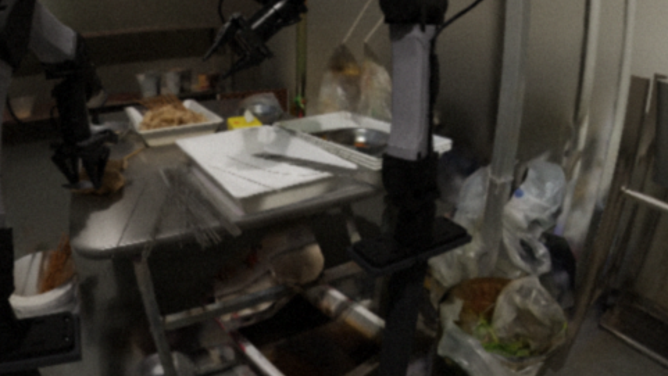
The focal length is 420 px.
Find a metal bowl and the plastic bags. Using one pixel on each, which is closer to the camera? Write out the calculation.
Metal bowl: pixel (265, 108), depth ~ 143.3 cm
Plastic bags: pixel (339, 96), depth ~ 130.3 cm
Compare the depths: 130.3 < 143.3
Closer: plastic bags
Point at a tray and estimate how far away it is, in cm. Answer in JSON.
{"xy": [321, 294], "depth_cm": 118.3}
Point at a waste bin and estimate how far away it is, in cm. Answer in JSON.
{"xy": [500, 304], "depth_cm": 93.2}
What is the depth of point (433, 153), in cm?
62.4
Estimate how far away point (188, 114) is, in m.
1.248
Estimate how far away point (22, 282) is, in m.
1.036
